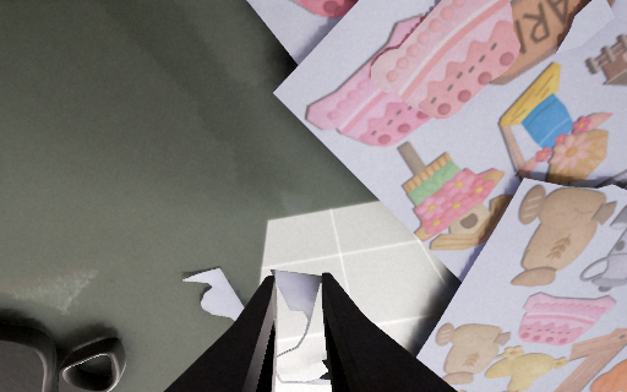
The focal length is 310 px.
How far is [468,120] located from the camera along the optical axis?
111 millimetres

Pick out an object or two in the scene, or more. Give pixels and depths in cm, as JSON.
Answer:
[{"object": "white paper scrap", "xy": [233, 308], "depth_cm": 15.1}, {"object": "sticker sheet", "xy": [499, 143], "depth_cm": 11.6}]

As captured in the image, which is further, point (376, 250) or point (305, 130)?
point (376, 250)

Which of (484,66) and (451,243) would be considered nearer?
(484,66)

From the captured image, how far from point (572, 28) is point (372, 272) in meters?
0.117

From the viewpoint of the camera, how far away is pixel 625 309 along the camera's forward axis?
6.24 inches

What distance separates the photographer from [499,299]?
0.150 meters

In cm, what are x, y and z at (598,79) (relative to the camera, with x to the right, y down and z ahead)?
(9.9, -4.1, 10.6)

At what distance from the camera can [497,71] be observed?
10.2 cm

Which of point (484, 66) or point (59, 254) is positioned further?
point (59, 254)

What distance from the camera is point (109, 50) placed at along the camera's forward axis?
10.0 cm

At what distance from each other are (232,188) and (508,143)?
10.8 centimetres

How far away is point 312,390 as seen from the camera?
7.54 inches

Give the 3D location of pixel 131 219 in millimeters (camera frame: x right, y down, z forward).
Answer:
(-76, 10, 129)

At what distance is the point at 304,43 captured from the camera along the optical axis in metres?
0.097

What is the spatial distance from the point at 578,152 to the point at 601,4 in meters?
0.050

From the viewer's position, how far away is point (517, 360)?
0.578 feet

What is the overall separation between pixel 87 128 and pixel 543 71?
16.1 centimetres
